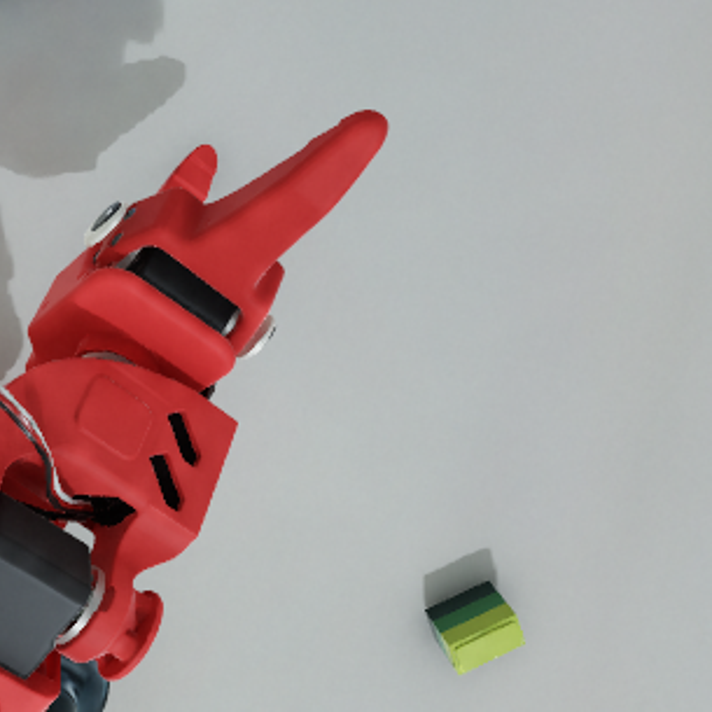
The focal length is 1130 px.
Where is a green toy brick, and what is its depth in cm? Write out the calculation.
Position in the image: (465, 626)
Endpoints: (438, 645), (510, 609)
Span in pixels = sqrt((510 - 438)**2 + (645 - 609)**2) = 80 px
Real span ~ 3.5 cm
Distance from the camera = focal length * real span / span in pixels = 1130 * 3.5 / 80 = 49.4 cm
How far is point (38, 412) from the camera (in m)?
0.282
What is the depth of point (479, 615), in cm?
48.3
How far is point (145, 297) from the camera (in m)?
0.297
